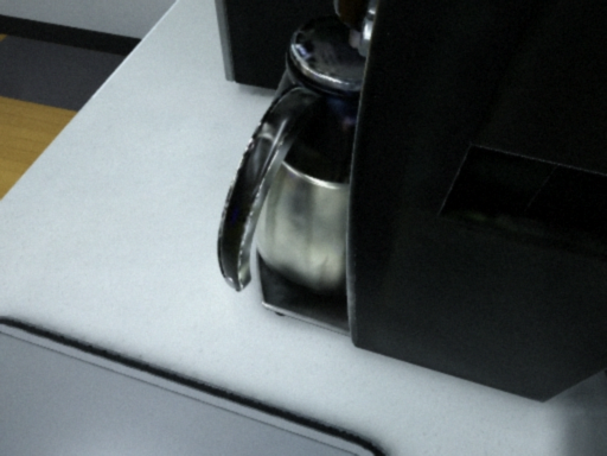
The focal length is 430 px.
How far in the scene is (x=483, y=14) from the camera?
5.22 inches

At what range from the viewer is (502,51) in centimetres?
13.9

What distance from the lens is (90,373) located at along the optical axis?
12.93 inches

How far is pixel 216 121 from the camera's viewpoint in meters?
0.533

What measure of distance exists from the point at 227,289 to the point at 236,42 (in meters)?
0.290

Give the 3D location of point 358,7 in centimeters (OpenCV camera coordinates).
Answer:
(2.8, -11.2, 21.7)

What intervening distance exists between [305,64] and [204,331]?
239mm

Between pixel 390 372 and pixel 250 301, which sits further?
pixel 250 301

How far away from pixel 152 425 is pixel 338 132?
9.65 inches

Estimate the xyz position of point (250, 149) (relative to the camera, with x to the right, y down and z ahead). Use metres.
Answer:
(-0.031, -0.046, 0.246)

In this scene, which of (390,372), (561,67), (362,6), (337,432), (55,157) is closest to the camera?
(561,67)

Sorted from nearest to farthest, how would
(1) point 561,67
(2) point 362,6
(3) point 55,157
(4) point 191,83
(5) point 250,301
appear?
(1) point 561,67 < (2) point 362,6 < (5) point 250,301 < (3) point 55,157 < (4) point 191,83

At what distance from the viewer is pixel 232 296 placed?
0.392 metres

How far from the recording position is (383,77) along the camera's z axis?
0.160m

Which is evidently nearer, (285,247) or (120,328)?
(285,247)

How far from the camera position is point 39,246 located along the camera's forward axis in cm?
41.8

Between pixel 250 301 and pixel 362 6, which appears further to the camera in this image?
pixel 250 301

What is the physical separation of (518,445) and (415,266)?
0.628 ft

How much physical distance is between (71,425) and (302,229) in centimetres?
21.8

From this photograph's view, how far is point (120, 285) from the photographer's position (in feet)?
1.298

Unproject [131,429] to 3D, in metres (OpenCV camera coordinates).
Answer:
(-0.124, 0.145, 0.306)

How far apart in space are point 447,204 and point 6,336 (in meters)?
0.352

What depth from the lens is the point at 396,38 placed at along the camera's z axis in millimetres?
147
